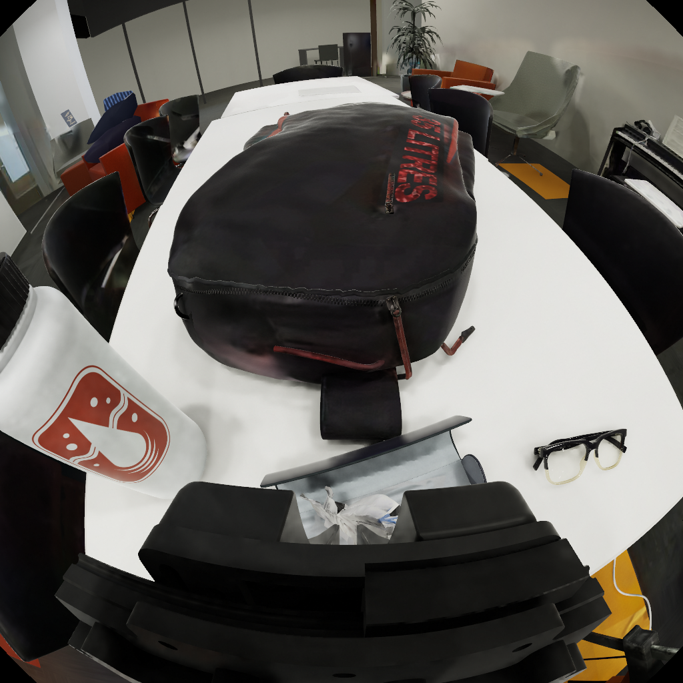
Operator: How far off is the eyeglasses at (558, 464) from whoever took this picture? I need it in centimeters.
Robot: 22 cm, roughly.
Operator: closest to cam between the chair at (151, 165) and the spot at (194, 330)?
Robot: Closer: the spot at (194, 330)
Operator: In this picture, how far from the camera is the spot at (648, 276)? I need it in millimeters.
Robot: The spot at (648, 276) sits about 478 mm away.
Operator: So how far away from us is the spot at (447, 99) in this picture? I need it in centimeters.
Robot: It's 100 cm away.
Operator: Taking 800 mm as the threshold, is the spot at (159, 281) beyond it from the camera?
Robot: No.
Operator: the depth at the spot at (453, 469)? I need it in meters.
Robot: Roughly 0.25 m from the viewpoint.
